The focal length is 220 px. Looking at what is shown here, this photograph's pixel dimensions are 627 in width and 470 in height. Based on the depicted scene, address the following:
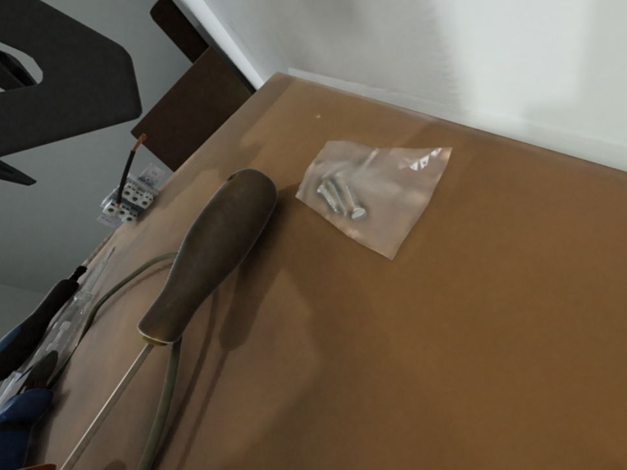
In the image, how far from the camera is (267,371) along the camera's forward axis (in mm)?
71

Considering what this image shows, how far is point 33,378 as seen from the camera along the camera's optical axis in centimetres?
15.3

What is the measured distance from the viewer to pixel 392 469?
0.04 meters

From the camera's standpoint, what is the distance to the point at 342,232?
82 millimetres

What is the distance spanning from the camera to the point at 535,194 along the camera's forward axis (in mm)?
54

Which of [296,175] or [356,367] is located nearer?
[356,367]

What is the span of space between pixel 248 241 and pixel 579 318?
0.10 m

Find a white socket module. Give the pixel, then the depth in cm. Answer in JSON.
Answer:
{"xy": [138, 193], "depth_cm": 26.1}

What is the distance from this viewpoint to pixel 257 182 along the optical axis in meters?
0.10

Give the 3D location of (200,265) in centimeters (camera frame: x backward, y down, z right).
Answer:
(-8.3, 1.1, -4.2)

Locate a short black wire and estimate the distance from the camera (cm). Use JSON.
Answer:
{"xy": [131, 158], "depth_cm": 23.7}

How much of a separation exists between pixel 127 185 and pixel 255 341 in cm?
27.2

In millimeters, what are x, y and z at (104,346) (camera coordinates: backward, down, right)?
(-147, 72, -136)

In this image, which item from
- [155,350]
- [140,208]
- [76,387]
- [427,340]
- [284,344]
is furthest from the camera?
[140,208]

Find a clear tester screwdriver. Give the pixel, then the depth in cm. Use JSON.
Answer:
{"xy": [56, 341], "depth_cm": 18.3}

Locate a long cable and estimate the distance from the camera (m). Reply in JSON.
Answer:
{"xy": [146, 457], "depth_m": 0.076}

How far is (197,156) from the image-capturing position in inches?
10.92

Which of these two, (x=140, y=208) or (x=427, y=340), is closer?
(x=427, y=340)

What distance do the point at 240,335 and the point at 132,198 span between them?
266 millimetres

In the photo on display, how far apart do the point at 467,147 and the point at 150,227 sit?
0.891ft

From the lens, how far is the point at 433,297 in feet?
0.18
